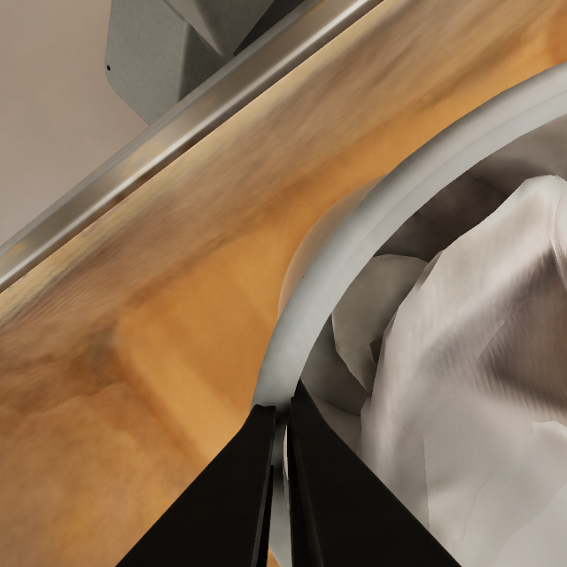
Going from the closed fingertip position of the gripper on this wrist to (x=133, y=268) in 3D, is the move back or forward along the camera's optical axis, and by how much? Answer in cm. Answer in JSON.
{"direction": "forward", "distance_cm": 6.0}

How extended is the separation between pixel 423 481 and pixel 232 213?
16.7 centimetres

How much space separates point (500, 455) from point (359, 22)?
163 mm

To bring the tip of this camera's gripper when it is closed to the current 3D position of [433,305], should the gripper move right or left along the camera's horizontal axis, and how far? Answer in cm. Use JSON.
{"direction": "right", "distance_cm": 6.5}

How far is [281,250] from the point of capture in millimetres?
243

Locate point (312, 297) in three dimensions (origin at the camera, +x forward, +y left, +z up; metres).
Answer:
(0.076, -0.007, -0.004)

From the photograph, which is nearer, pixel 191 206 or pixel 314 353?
pixel 191 206

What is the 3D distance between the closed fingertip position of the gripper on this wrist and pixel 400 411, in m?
0.056

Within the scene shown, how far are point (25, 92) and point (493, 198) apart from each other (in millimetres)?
1466

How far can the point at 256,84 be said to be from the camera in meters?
0.080

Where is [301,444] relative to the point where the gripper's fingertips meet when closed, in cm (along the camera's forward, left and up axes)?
(-4.6, -0.4, 0.5)

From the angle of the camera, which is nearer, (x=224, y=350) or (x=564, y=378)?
(x=564, y=378)

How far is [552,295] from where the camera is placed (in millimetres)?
125

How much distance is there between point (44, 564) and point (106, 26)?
135.8cm

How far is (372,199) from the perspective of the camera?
0.237 feet

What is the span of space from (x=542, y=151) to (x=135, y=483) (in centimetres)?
34.9

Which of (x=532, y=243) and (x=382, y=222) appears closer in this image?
(x=382, y=222)

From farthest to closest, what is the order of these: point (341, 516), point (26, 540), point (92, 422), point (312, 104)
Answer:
point (92, 422)
point (26, 540)
point (312, 104)
point (341, 516)

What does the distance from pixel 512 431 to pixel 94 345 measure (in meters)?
0.293

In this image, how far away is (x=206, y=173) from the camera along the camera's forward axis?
0.108m

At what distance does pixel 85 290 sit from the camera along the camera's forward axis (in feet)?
0.500

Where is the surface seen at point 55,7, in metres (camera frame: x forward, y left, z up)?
(0.968, 0.748, 0.904)

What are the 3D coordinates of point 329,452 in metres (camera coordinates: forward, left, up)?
(0.060, -0.009, -0.034)

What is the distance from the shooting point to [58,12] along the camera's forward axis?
971 mm

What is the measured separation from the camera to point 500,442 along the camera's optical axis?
0.402 ft

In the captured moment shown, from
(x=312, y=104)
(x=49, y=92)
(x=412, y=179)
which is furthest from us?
(x=49, y=92)

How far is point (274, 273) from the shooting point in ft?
0.811
